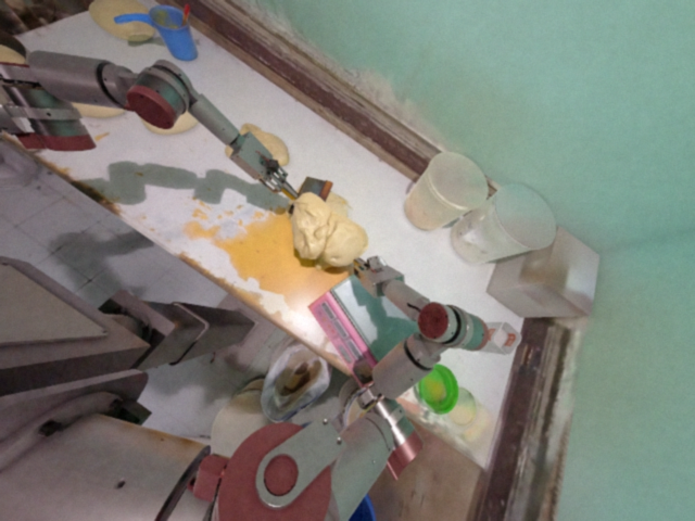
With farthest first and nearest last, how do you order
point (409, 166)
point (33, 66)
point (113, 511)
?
point (409, 166) → point (33, 66) → point (113, 511)

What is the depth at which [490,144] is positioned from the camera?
754mm

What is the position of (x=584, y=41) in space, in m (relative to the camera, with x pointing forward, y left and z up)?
(0.487, -0.573, 0.529)

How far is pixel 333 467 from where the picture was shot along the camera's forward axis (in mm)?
211

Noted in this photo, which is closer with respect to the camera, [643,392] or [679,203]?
[643,392]

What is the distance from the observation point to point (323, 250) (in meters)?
0.629

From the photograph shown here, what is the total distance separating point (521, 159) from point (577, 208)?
29.4 centimetres

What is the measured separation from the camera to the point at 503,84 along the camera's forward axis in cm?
61.4

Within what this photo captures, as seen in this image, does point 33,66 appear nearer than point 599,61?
Yes

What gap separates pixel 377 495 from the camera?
1.031m

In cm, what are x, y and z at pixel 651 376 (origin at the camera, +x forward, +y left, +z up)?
(53.6, -80.7, -30.7)

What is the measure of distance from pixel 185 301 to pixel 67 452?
5.028ft

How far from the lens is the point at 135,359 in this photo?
0.356m

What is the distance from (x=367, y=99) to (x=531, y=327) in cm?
121.6

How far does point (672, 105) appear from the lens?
0.490 meters

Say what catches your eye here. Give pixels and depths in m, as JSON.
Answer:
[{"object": "white container", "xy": [487, 237], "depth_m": 0.783}, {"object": "carton", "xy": [563, 267], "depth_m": 0.746}, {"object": "weighing scale", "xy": [335, 331], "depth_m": 0.697}]

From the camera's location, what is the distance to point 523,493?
594 millimetres

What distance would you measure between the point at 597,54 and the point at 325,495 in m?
0.996
